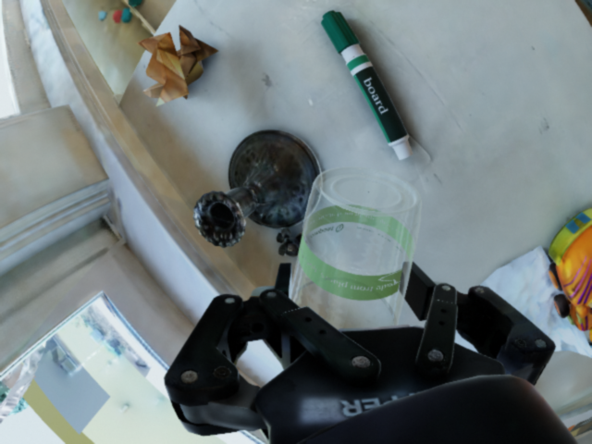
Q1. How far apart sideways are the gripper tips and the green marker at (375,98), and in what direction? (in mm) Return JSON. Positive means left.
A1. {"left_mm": -22}

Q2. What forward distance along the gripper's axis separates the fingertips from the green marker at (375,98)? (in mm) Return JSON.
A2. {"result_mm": 27}

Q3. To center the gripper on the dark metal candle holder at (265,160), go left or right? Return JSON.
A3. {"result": "left"}

